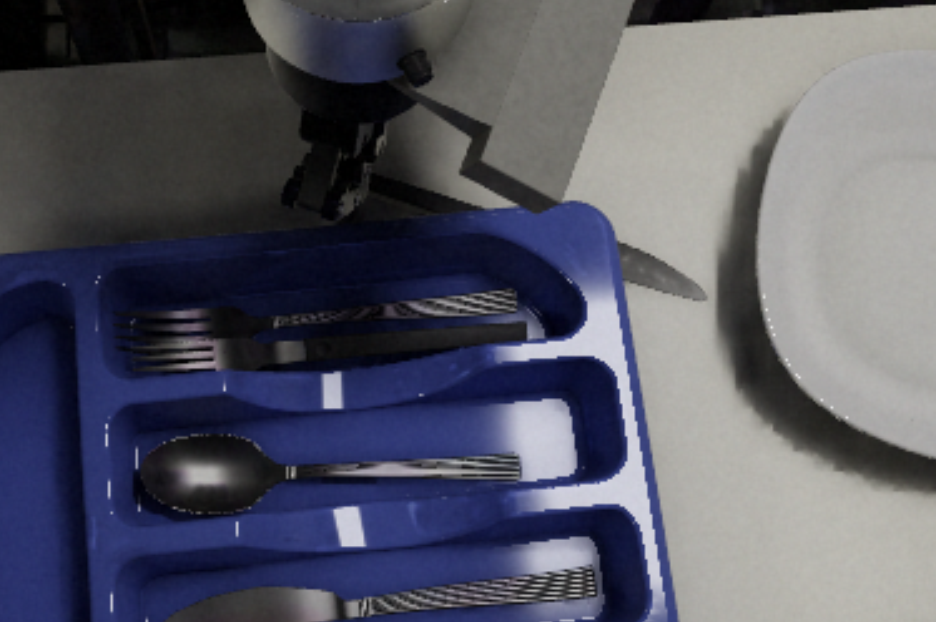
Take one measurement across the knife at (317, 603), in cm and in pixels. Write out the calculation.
Actual span ≈ 20.5 cm
Endpoints: (165, 619), (594, 574)
Span in the image = √((594 − 165)² + (619 − 574)²) = 431 px
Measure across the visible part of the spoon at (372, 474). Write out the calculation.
Actual span ≈ 18.4 cm
Endpoints: (140, 474), (521, 474)
Span in the image = 521 − 140 = 381 px
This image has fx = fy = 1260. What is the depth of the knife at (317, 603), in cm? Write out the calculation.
Depth = focal length × actual span / span in the image = 1260 × 20.5 / 431 = 59.9 cm
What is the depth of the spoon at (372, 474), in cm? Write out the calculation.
Depth = focal length × actual span / span in the image = 1260 × 18.4 / 381 = 60.9 cm
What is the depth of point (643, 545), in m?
0.567
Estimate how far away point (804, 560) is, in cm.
61.1
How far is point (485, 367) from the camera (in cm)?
58.8
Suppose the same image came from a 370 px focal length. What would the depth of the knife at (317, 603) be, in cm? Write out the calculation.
Depth = focal length × actual span / span in the image = 370 × 20.5 / 431 = 17.6 cm
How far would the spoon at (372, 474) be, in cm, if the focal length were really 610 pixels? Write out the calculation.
Depth = focal length × actual span / span in the image = 610 × 18.4 / 381 = 29.5 cm
